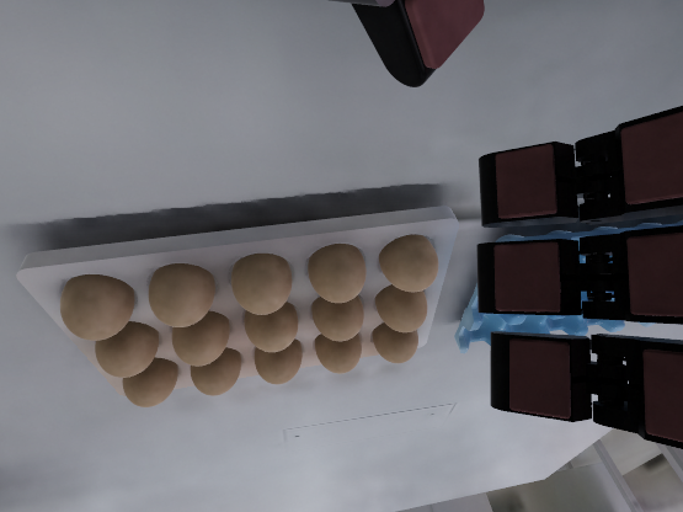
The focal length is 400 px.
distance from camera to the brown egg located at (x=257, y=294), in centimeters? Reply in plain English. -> The brown egg located at (x=257, y=294) sits 26.1 centimeters from the camera.
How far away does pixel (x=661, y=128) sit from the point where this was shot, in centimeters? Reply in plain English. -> Pixel (x=661, y=128) lies at roughly 11.2 centimeters from the camera.
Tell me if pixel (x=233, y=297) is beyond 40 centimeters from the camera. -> No.
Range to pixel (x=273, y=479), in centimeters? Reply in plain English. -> Seen from the camera, pixel (x=273, y=479) lies at a depth of 69.0 centimeters.
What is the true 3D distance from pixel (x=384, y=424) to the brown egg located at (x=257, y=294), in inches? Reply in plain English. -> The distance of pixel (x=384, y=424) from the brown egg located at (x=257, y=294) is about 16.9 inches.
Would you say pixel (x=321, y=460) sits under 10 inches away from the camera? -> No.
